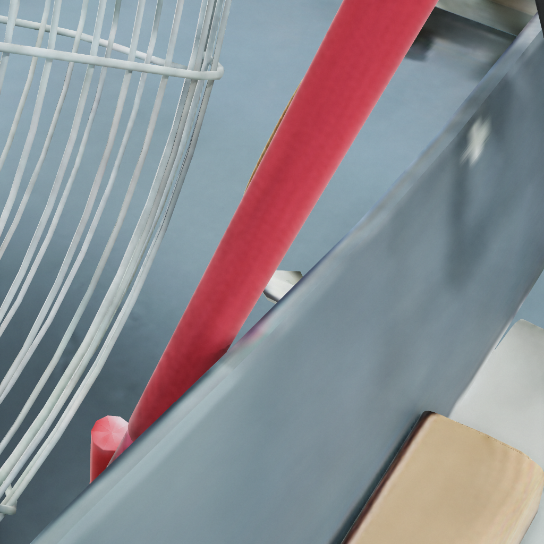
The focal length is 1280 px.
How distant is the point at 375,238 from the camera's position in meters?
0.474

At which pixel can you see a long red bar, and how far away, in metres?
(232, 275), 0.392 metres

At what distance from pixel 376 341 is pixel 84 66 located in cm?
166.6

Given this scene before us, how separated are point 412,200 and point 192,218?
4.419ft

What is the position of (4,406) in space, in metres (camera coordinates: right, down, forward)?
(-0.332, 0.167, 1.591)

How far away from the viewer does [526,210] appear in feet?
1.946

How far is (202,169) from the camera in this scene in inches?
74.79

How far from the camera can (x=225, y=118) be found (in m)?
1.983

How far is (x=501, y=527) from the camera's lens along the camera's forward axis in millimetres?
496

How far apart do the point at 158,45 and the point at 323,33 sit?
276mm

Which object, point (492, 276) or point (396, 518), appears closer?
point (396, 518)

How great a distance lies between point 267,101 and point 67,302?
0.505 metres

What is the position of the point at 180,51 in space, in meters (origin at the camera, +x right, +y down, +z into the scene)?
(-0.151, -0.362, 2.107)

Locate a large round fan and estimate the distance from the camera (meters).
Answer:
(147, 220), 0.473 meters

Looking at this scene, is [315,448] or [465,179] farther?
[465,179]

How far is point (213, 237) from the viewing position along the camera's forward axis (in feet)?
5.900

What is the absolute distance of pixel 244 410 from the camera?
43.1 cm

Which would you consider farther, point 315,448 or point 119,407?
point 119,407

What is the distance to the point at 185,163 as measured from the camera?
48.3 cm
